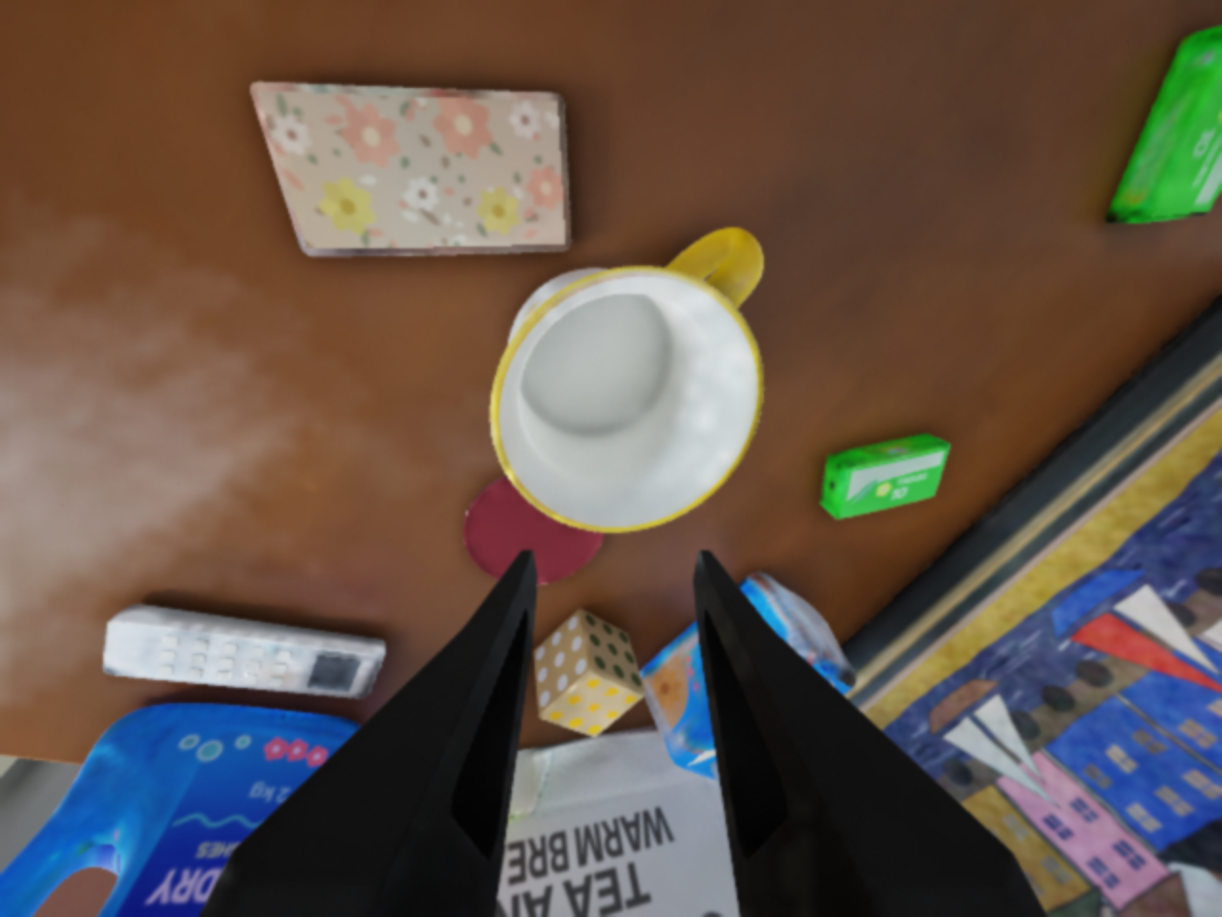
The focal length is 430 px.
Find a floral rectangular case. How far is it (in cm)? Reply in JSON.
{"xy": [443, 180], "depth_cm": 16.7}
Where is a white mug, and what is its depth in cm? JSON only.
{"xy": [650, 442], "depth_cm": 22.0}
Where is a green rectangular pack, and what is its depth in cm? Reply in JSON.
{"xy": [862, 474], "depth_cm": 28.9}
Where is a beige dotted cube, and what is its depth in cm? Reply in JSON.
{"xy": [573, 665], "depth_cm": 28.4}
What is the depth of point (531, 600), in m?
0.115
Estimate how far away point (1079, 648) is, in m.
0.307
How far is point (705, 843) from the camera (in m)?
0.336
